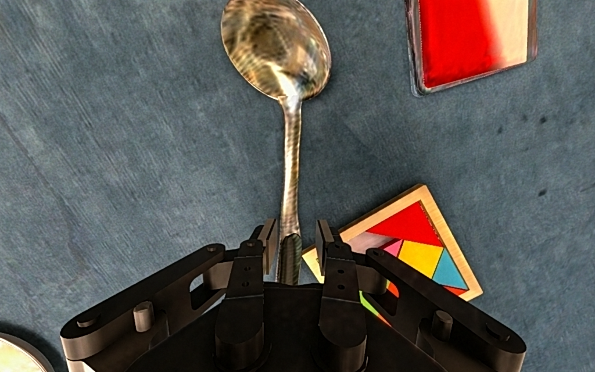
Aiming the tool tip at the metal ladle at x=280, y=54 without moving forward requires 1.1 cm to the left and 12.6 cm up.
The lateral correction needed for the spot at x=457, y=231 is to the right.
Straight-line range from the fingertips to the spot at x=572, y=134: 23.5 cm.
Along the gripper's pointing direction, the metal ladle lies ahead of the fingertips by 2.3 cm.
